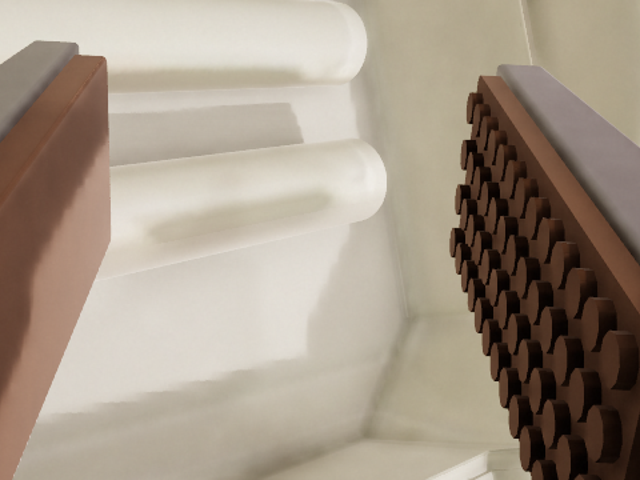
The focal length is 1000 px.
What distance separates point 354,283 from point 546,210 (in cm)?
26.1

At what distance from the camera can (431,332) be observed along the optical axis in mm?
339

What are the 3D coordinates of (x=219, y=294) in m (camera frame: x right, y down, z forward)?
(-0.029, 0.015, 0.285)

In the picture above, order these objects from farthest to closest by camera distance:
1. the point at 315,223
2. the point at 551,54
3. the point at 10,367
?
the point at 551,54 > the point at 315,223 > the point at 10,367

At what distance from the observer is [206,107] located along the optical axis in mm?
294

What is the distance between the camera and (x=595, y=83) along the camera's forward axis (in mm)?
313

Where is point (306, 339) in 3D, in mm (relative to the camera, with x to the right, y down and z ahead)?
(-4, 31, 310)

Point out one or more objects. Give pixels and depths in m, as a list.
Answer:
- white hollow tube (206,216): 0.248 m

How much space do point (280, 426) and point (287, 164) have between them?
0.078 meters

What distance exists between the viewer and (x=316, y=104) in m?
0.333

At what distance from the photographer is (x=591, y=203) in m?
0.068

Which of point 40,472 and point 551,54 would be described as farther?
point 551,54

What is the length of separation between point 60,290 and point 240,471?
0.682 ft

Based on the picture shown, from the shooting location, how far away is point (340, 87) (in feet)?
1.131

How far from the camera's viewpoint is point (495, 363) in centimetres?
8.2

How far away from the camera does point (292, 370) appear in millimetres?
303

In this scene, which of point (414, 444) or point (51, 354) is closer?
point (51, 354)

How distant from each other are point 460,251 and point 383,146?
0.842 ft
